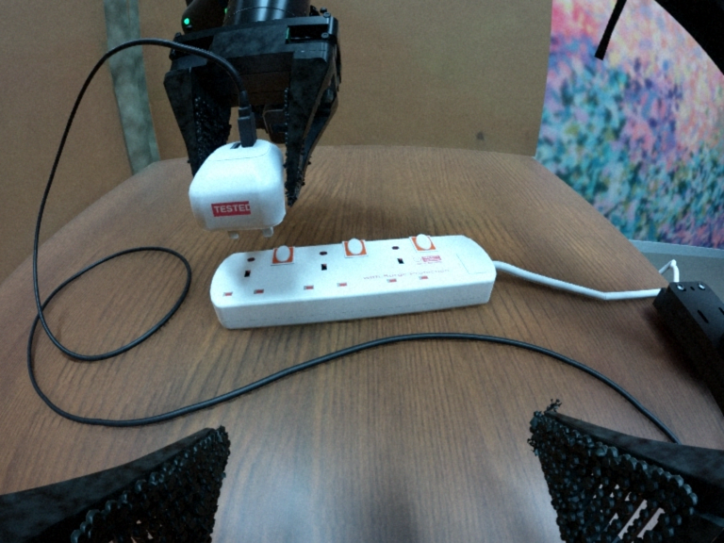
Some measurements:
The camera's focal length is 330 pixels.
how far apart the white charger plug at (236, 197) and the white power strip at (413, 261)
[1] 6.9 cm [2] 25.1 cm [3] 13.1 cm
[3] 13.1 cm
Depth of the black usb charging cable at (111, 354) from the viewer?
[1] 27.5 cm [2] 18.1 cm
[2] 18.1 cm
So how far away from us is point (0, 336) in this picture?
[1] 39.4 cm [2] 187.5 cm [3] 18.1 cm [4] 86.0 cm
[3] 18.1 cm
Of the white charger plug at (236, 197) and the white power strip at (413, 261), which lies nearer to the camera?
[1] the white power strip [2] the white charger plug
[2] the white charger plug
